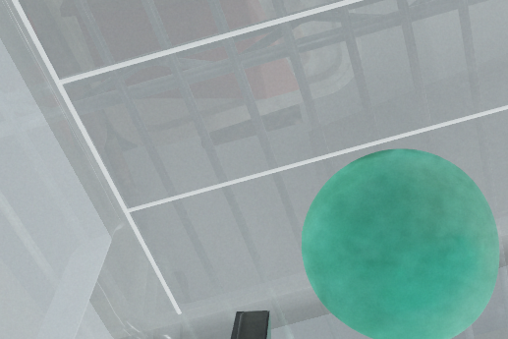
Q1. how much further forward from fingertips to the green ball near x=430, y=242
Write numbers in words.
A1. Fifty-one millimetres.

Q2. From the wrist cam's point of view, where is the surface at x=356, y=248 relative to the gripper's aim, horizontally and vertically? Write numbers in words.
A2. Sixteen millimetres left, zero millimetres up.

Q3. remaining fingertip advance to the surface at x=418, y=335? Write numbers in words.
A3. Fifty-six millimetres.

